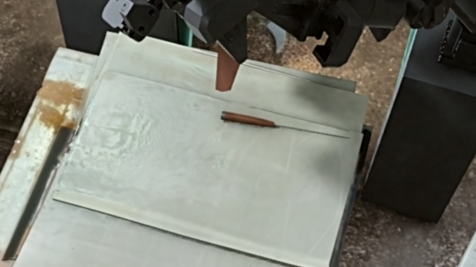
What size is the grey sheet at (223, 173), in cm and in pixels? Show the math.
Real size: about 35.1 cm
Endpoints: (78, 137), (345, 204)
Size in pixels = sqrt((345 - 78)^2 + (204 - 137)^2) = 275 px
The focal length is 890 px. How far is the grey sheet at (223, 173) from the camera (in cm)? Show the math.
Distance from the camera = focal length * real size / size in pixels = 890 * 35.1 / 275 = 113.6 cm
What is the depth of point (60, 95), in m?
1.231
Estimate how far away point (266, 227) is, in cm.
108.5
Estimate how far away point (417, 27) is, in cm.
105.3
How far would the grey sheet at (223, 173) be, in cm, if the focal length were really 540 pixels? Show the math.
Distance from the camera = focal length * real size / size in pixels = 540 * 35.1 / 275 = 68.9 cm
